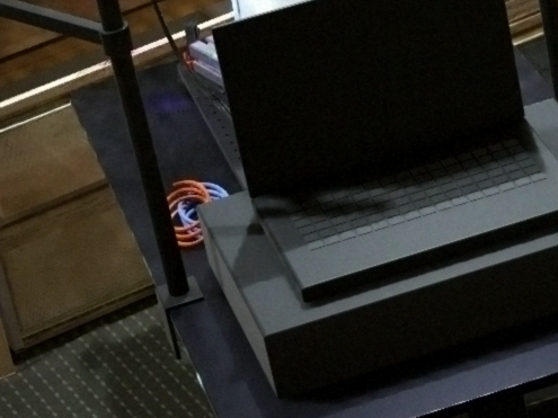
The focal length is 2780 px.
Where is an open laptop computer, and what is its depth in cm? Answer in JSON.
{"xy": [393, 140], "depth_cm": 341.9}
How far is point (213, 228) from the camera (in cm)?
339.1
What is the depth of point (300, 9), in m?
3.31
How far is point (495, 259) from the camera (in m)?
3.21
